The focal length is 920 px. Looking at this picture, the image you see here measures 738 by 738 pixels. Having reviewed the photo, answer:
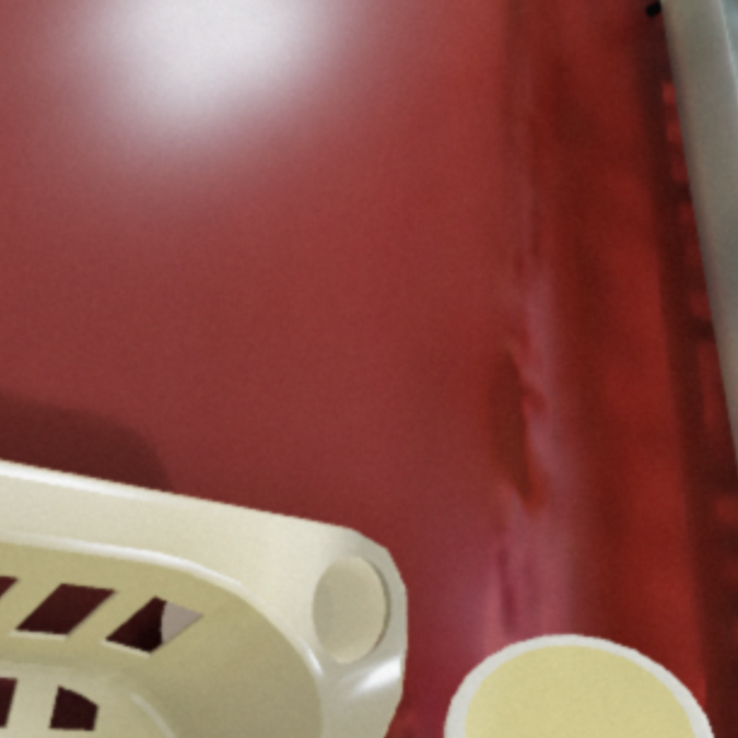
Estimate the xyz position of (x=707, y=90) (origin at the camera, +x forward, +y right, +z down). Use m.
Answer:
(0.360, 0.143, -0.117)

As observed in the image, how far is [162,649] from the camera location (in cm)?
17.2

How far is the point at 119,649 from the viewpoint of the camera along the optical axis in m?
0.172

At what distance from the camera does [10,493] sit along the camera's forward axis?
0.139 m

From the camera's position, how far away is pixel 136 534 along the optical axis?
5.84 inches

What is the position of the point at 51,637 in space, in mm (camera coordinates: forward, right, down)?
(166, -51, 42)

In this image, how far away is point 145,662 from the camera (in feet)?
0.577

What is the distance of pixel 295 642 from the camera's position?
0.529 feet

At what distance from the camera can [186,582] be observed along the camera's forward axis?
0.155m

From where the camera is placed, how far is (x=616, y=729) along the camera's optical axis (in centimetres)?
8.1

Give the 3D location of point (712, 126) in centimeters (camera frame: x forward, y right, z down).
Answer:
(35.6, 14.2, -10.0)

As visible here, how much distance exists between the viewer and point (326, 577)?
18.3 centimetres
